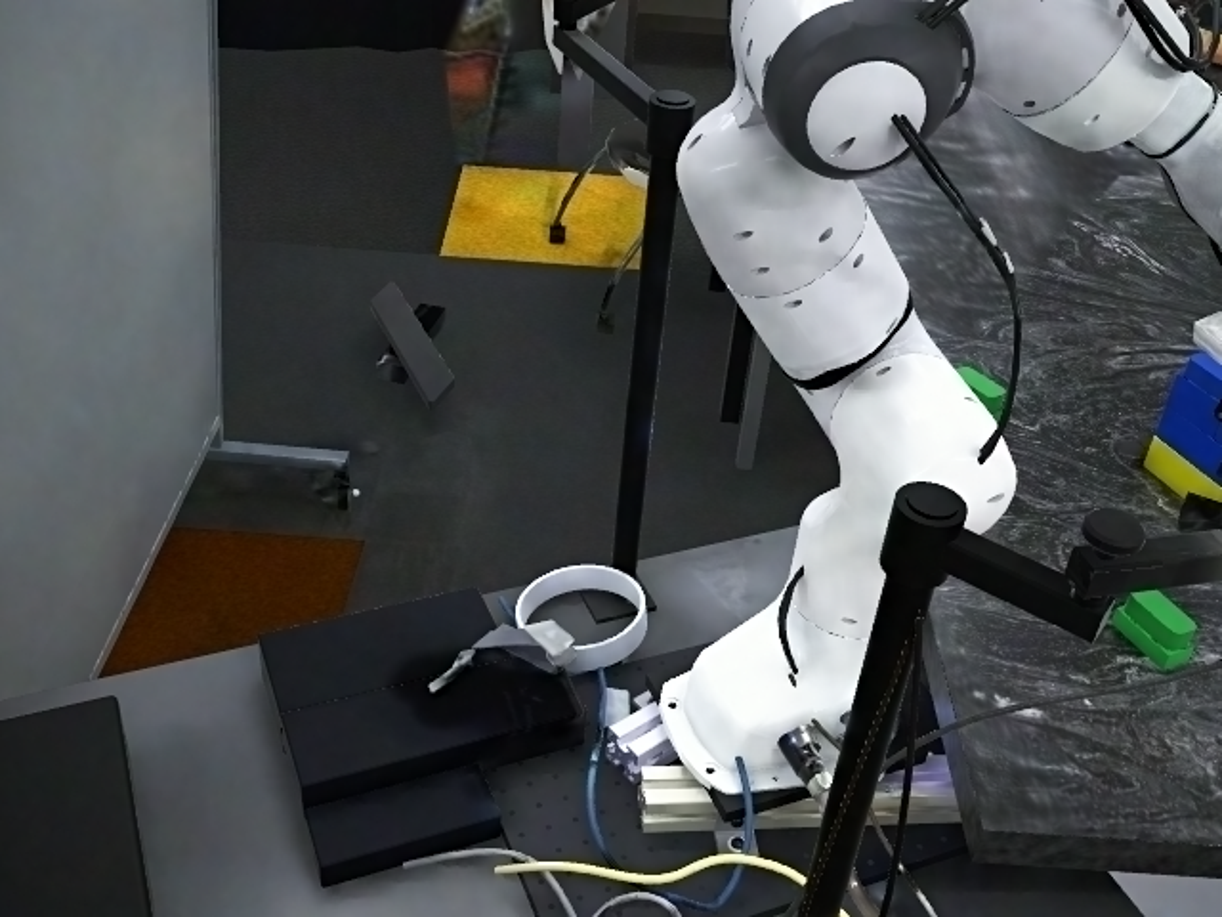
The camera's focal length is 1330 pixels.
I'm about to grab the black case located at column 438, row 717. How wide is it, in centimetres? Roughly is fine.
26 cm.
